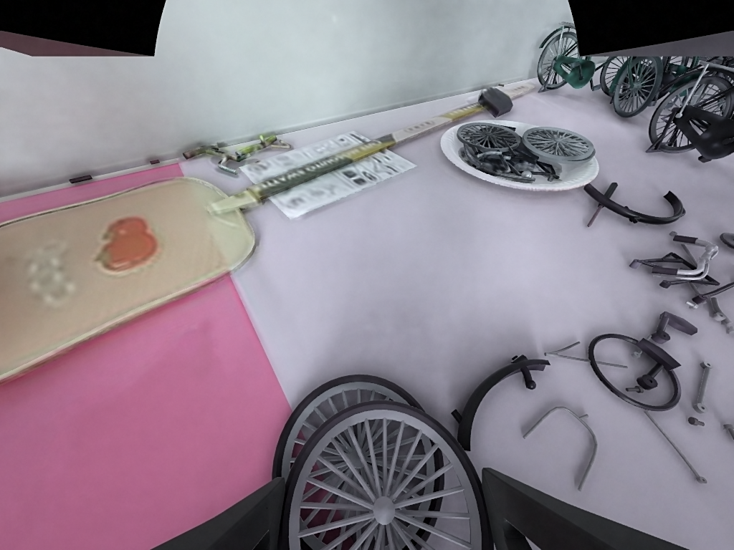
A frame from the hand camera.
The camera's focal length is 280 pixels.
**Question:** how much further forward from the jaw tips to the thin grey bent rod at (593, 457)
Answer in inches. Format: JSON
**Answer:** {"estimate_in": 0.9}

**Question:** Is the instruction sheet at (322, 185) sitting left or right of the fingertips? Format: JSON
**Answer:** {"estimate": "left"}

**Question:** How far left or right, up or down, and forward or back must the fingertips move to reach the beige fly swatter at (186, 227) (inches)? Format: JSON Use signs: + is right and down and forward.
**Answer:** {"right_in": -5.5, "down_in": -4.4, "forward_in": 4.4}

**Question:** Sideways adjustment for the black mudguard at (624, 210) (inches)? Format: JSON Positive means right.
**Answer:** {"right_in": 7.8}

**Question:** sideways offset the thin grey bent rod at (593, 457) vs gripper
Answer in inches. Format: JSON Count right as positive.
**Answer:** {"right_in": 3.5}

